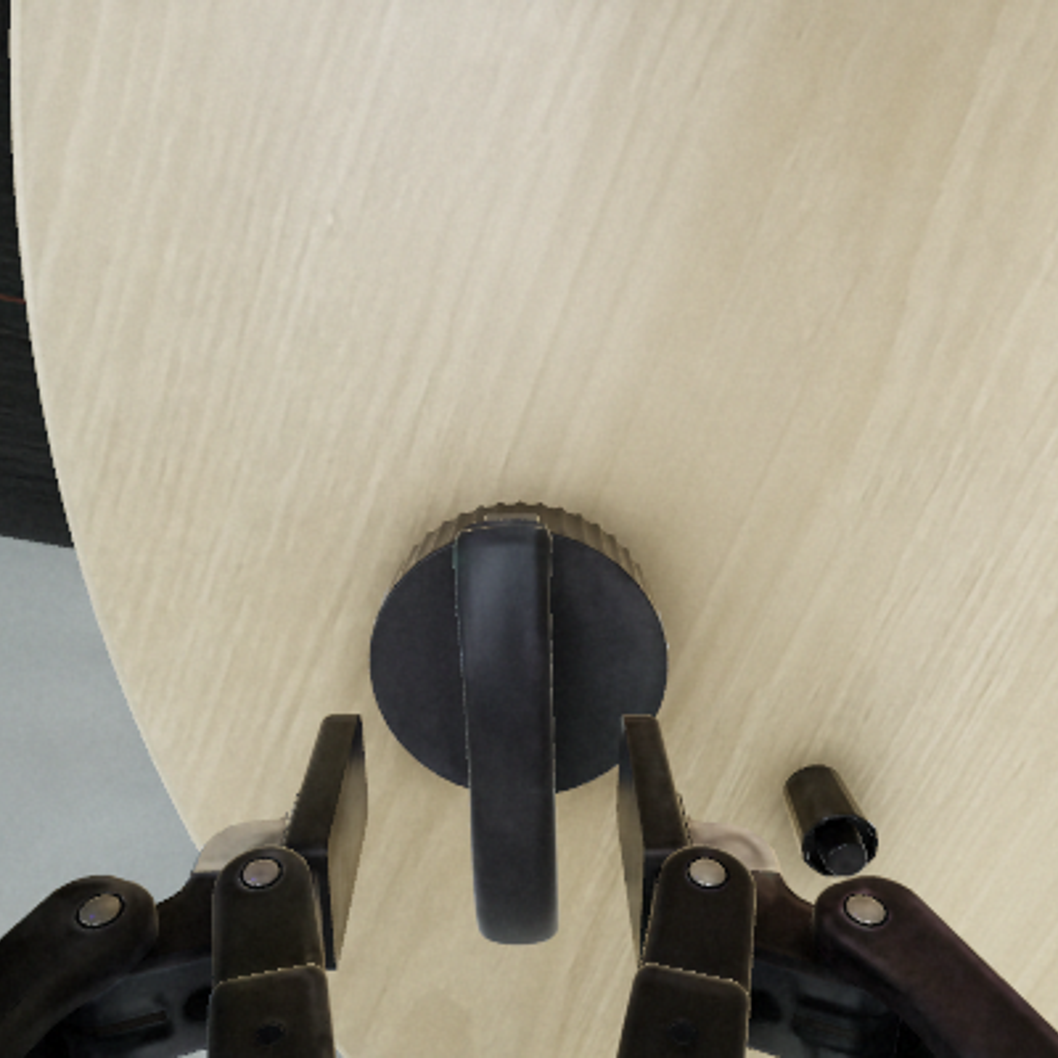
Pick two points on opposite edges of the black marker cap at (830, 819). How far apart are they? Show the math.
Physical span ≈ 1.8 cm
Endpoints: (796, 842), (859, 801)
Apparent span = √((859 − 796)² + (842 − 801)²) = 75 px
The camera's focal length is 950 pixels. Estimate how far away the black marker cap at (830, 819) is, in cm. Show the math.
Depth = focal length × physical span ÷ apparent span = 950 × 1.8 ÷ 75 = 22.8 cm
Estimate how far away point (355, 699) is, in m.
0.24
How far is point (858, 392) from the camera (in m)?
0.21
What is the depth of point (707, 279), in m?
0.21
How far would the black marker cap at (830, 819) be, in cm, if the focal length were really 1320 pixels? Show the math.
Depth = focal length × physical span ÷ apparent span = 1320 × 1.8 ÷ 75 = 31.7 cm
